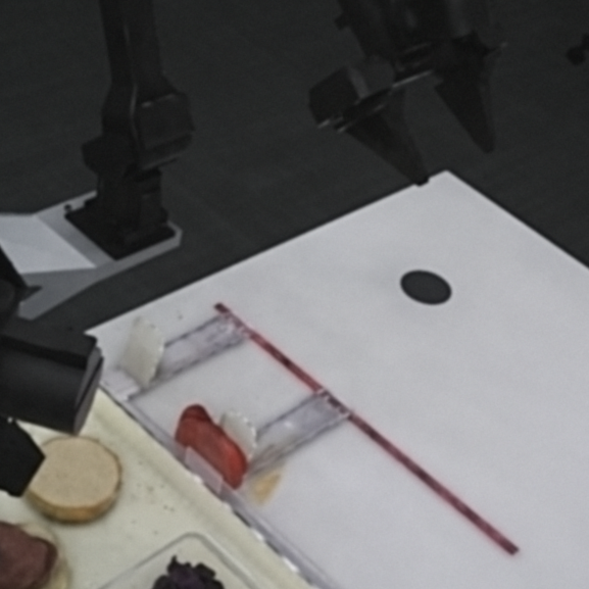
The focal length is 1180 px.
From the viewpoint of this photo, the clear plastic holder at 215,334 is 118.8 centimetres away.
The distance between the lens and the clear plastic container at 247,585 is 90.9 centimetres.
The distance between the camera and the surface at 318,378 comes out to 117.2 centimetres.
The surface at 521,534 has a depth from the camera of 105.8 centimetres.
